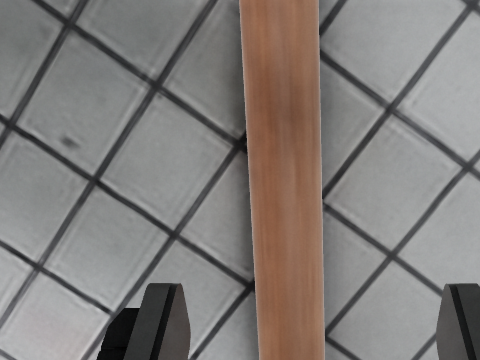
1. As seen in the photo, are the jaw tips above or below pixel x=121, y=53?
Below.
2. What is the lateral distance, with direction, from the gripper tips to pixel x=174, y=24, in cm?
Left 5.1 cm.
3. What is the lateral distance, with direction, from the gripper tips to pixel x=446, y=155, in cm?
Right 5.1 cm.
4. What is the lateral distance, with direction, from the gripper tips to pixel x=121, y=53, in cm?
Left 7.2 cm.
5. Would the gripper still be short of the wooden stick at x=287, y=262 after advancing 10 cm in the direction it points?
No.
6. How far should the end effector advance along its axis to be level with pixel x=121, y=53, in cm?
11.5 cm.
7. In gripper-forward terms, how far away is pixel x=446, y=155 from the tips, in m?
0.099 m.
